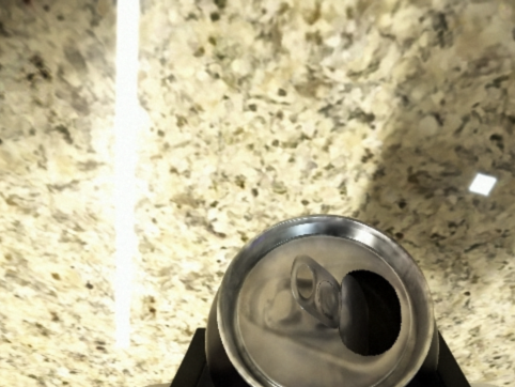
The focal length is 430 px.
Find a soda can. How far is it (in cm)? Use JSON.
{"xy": [307, 281], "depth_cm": 11.5}
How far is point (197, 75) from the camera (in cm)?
18.8
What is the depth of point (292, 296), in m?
0.112
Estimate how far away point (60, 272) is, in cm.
26.4
